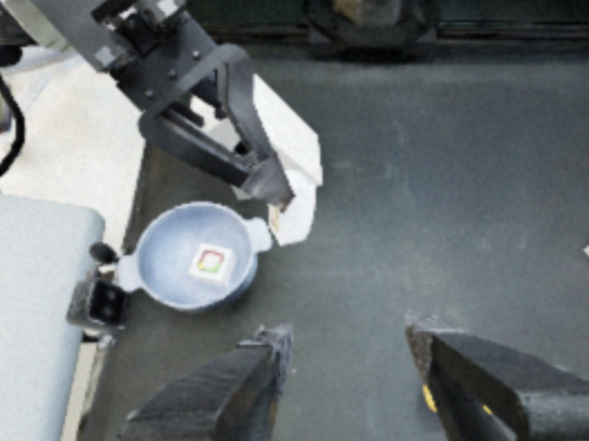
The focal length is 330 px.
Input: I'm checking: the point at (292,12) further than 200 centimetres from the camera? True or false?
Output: false
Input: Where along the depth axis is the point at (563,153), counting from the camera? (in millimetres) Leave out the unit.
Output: 433
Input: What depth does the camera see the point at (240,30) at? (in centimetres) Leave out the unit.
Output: 58.9
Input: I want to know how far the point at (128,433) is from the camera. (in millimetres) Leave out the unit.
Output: 64
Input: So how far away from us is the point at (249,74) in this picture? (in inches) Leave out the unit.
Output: 6.4
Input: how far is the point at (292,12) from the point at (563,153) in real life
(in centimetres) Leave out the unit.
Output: 47.2
